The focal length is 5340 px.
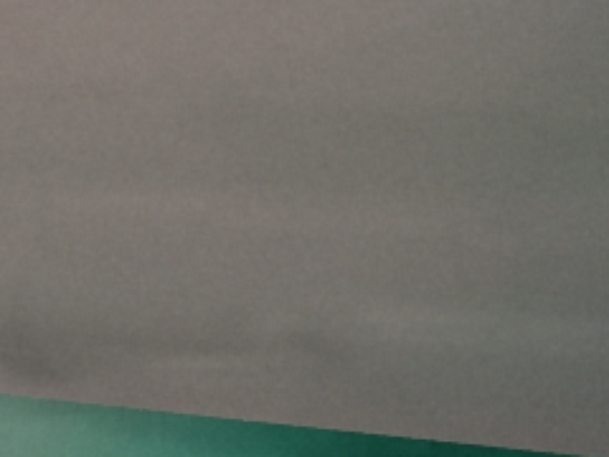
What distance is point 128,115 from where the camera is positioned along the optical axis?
177.9 centimetres

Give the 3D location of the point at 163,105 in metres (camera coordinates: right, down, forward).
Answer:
(-0.047, -0.041, 1.772)

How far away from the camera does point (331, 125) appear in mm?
1771

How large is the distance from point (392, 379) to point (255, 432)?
61 mm

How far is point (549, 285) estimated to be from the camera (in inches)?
72.20

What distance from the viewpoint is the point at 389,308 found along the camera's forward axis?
6.090 feet

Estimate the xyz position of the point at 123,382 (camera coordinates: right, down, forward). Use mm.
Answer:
(-65, 55, 1915)

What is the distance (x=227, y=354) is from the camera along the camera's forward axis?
6.207ft

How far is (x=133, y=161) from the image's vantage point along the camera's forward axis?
1.800 m

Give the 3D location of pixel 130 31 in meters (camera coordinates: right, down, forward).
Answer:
(-0.057, -0.064, 1.740)

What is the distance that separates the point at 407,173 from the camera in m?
1.788

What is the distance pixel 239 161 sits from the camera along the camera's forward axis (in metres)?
1.793

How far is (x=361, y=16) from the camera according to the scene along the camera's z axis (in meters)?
1.719
